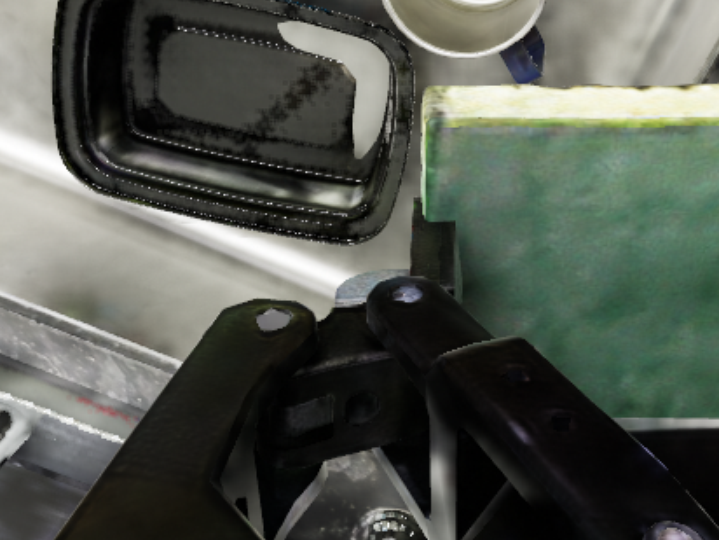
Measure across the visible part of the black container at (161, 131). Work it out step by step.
True span ≈ 23.2 cm
Edges: (50, 70), (409, 142)
Span in pixels = √((409 - 50)² + (142 - 70)²) = 366 px
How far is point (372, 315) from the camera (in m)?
0.118
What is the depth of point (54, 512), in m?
0.528
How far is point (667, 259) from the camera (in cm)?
15.7
